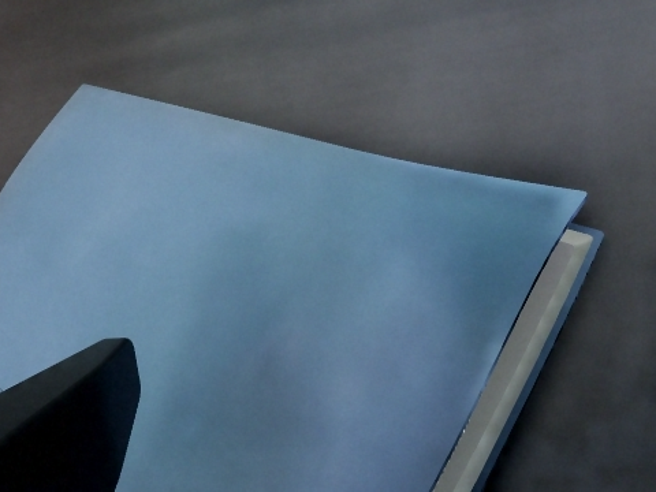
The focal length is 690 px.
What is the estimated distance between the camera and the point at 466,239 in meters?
0.150

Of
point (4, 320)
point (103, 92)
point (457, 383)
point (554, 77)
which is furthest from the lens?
point (103, 92)

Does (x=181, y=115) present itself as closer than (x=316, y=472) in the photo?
No

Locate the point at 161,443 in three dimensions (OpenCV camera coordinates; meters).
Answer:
(-0.040, 0.048, 0.170)

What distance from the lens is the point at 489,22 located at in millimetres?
201

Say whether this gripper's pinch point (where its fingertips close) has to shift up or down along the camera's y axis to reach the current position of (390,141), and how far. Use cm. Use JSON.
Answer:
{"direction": "up", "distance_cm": 4.9}

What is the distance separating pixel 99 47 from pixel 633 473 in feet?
0.948

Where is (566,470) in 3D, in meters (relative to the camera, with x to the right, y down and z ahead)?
(0.049, 0.046, 0.140)

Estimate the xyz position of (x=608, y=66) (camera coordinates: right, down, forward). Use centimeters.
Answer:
(7.1, -4.6, 17.3)

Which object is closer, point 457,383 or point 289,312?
point 457,383

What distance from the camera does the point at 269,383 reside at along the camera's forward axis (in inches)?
6.44

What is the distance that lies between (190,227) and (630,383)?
0.403ft

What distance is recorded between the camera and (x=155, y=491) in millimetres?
162

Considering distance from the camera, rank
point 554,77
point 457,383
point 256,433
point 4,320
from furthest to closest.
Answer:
point 4,320
point 554,77
point 256,433
point 457,383

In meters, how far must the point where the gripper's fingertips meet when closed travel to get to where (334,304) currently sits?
0.055

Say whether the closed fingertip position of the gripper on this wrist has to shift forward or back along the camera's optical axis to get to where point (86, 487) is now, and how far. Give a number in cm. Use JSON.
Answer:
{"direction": "back", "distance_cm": 1.8}

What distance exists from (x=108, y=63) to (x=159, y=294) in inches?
6.33

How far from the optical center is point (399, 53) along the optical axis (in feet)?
0.709

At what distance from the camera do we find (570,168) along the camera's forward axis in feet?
0.549

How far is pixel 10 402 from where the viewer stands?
3.32 inches

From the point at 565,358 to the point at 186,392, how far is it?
9.2 cm

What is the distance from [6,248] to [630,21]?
216 mm

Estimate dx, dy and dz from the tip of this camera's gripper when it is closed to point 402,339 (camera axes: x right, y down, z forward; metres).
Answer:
(0.002, 0.002, 0.038)

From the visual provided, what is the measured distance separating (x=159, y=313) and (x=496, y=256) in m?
0.096

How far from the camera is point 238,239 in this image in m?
0.188

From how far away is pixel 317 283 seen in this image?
0.168 m
